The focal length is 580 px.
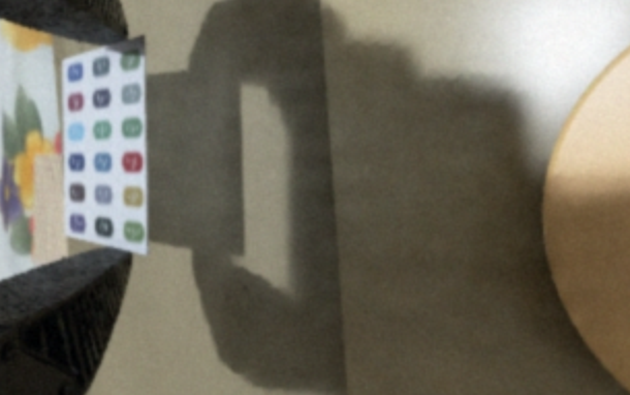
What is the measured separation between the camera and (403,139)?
0.547 ft

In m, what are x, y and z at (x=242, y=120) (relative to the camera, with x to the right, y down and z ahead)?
(-0.025, -0.027, 0.204)

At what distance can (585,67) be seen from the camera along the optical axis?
0.447 ft

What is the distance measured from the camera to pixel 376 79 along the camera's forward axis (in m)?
0.170

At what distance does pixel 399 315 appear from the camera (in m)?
0.173

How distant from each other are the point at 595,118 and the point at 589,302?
0.131 feet

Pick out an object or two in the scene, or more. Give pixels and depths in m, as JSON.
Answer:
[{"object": "small label sticker sheet", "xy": [100, 94], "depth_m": 0.195}]

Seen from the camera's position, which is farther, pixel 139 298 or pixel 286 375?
pixel 139 298

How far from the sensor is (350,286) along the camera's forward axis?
18.2 centimetres

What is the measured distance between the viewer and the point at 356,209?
0.585ft

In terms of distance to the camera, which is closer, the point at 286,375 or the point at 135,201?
the point at 135,201

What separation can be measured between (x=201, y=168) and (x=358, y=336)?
0.274 feet

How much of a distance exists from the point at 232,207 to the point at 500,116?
0.333 ft

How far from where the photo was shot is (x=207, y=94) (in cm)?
21.2

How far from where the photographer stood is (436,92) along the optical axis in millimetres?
159

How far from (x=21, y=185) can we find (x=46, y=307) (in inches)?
6.91

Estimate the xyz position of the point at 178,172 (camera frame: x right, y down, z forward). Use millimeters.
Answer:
(-51, -10, 224)
